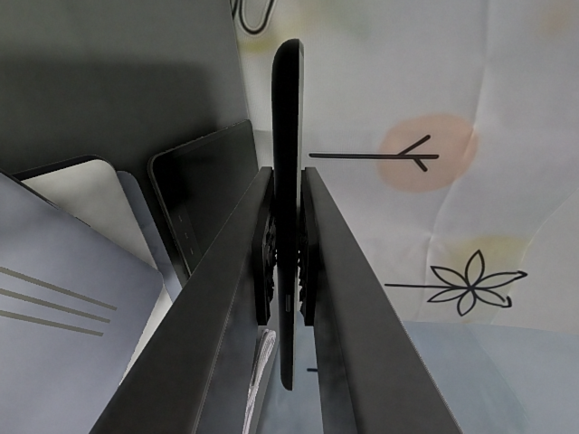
**need distance point x=341, y=237 to the black tablet at x=283, y=91
No need to be exact.**
3 cm

**From this vantage point, how far off is the black tablet at x=283, y=91? No need to be exact.**
4 cm

**Pick the farther one: point x=207, y=34 or point x=341, y=237.**
point x=207, y=34

**Say the depth of point x=114, y=33. No need to be exact.**
14 cm

**Work out how far point x=105, y=146 is from the camera's viewpoint. No need to be exact.**
13 cm

**Is point x=229, y=161 or point x=12, y=386 the nearer one?**
point x=12, y=386

**How far are point x=114, y=33 and point x=52, y=106 from each other? No need to be exact.**
6 cm

